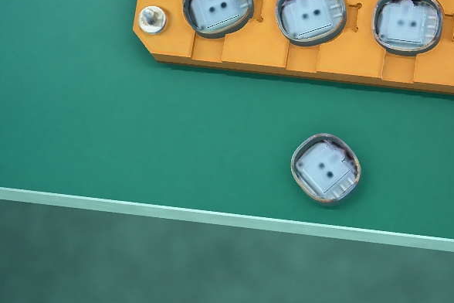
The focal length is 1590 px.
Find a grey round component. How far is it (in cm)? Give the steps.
Position in the image: (417, 18)
Opposite edges: (371, 25), (442, 25)
Apparent span = 442 − 371 = 71 px
True span ≈ 2.9 cm
Depth = focal length × true span / apparent span = 1590 × 2.9 / 71 = 64.9 cm
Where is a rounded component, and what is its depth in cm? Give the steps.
Position in the image: (323, 162)
Opposite edges: (301, 143), (352, 194)
Apparent span = √((352 − 301)² + (194 − 143)²) = 72 px
True span ≈ 3.0 cm
Depth = focal length × true span / apparent span = 1590 × 3.0 / 72 = 66.2 cm
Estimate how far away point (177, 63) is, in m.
0.674
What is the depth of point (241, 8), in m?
0.664
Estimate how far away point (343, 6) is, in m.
0.652
